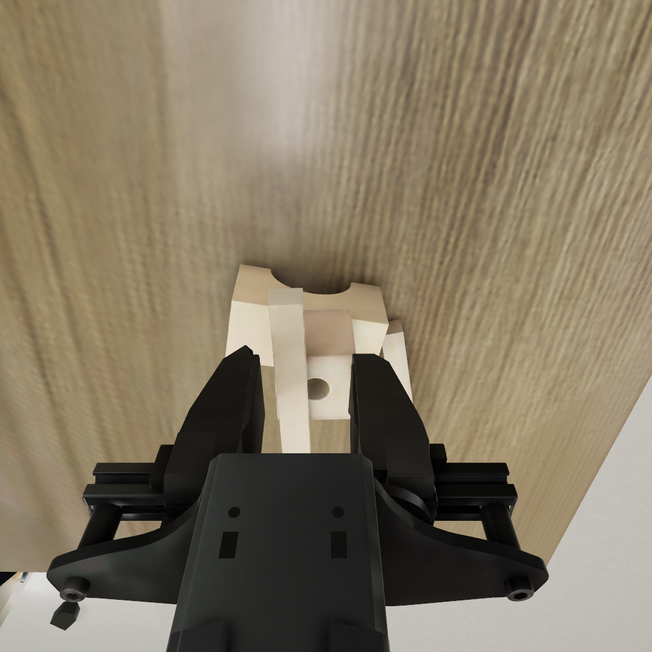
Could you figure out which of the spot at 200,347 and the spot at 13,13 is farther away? The spot at 200,347
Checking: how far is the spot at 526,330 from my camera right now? Around 242 mm
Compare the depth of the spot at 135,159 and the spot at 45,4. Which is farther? The spot at 135,159
